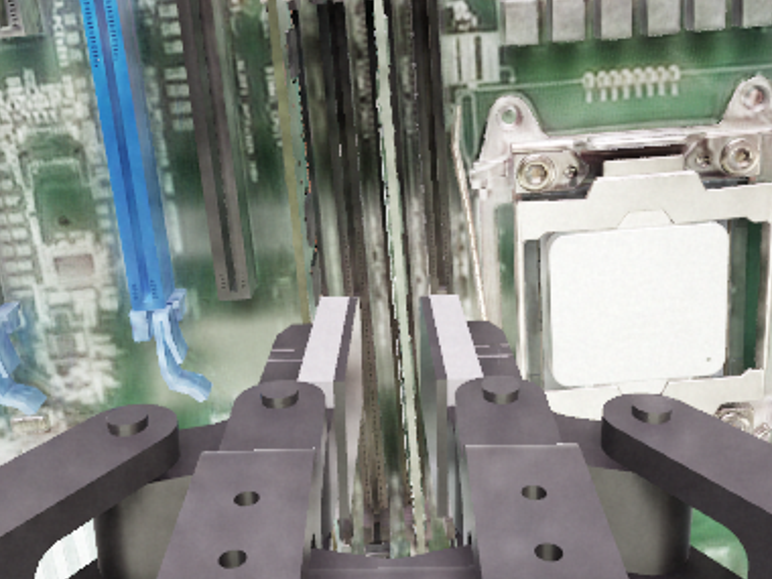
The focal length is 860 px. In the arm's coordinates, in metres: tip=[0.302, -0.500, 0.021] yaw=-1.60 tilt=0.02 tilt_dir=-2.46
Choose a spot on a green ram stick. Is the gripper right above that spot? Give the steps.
Green ram stick: pixel (401, 299)
Spot straight below the gripper: (386, 261)
Offset right in the image ≈ 0.003 m
Offset up in the image ≈ 0.001 m
Image right, in the arm's axes = (cos(yaw), sin(yaw)) = (cos(-1.60), sin(-1.60)) = (-0.029, -1.000)
Image up, in the arm's axes = (-sin(yaw), cos(yaw)) = (1.000, -0.029)
Move = offset right × image right + offset up × image up = 0.003 × (-0.029, -1.000) + 0.001 × (1.000, -0.029) = (0.001, -0.003) m
New position = tip + move = (0.302, -0.500) + (0.001, -0.003) = (0.303, -0.503) m
Length of the move = √(0.001² + (-0.003)²) = 0.003 m
Lined up (within 0.02 m)? 0.003 < 0.02, so yes
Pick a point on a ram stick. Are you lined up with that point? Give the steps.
Ram stick: pixel (291, 106)
Spot straight below the gripper: (386, 261)
Offset right in the image ≈ -0.018 m
Offset up in the image ≈ 0.039 m
Image right, in the arm's axes = (cos(yaw), sin(yaw)) = (cos(-1.60), sin(-1.60)) = (-0.029, -1.000)
Image up, in the arm's axes = (-sin(yaw), cos(yaw)) = (1.000, -0.029)
Move = offset right × image right + offset up × image up = -0.018 × (-0.029, -1.000) + 0.039 × (1.000, -0.029) = (0.040, 0.017) m
New position = tip + move = (0.302, -0.500) + (0.040, 0.017) = (0.342, -0.483) m
Length of the move = √(0.040² + 0.017²) = 0.043 m
Lined up (within 0.02 m)? 0.043 ≥ 0.02, so no
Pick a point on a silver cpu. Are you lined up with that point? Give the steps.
Silver cpu: pixel (640, 297)
Spot straight below the gripper: (386, 261)
Offset right in the image ≈ 0.060 m
Offset up in the image ≈ -0.009 m
Image right, in the arm's axes = (cos(yaw), sin(yaw)) = (cos(-1.60), sin(-1.60)) = (-0.029, -1.000)
Image up, in the arm's axes = (-sin(yaw), cos(yaw)) = (1.000, -0.029)
Move = offset right × image right + offset up × image up = 0.060 × (-0.029, -1.000) + (-0.009) × (1.000, -0.029) = (-0.011, -0.060) m
New position = tip + move = (0.302, -0.500) + (-0.011, -0.060) = (0.291, -0.560) m
Length of the move = √((-0.011)² + (-0.060)²) = 0.061 m
Lined up (within 0.02 m)? 0.061 ≥ 0.02, so no
